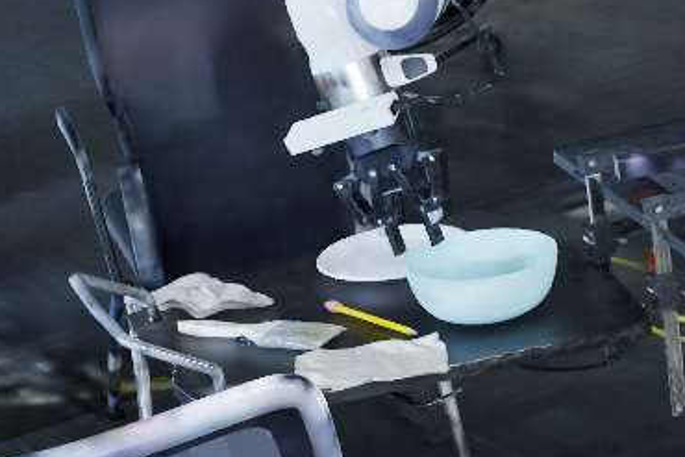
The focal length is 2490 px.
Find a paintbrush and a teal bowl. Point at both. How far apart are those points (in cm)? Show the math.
Paintbrush: pixel (289, 339), depth ≈ 275.8 cm
Teal bowl: pixel (469, 274), depth ≈ 284.2 cm
Offset across the image ≈ 21.7 cm
Depth offset = 284.2 - 275.8 = 8.4 cm
Distance = √(offset across the image² + depth offset²) = √(21.7² + 8.4²) = 23.3 cm
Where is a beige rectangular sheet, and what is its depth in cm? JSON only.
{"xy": [428, 354], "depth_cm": 267.0}
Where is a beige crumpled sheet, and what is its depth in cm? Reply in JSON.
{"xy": [208, 298], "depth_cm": 289.9}
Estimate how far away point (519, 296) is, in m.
2.70
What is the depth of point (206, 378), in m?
2.72
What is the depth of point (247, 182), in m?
3.92
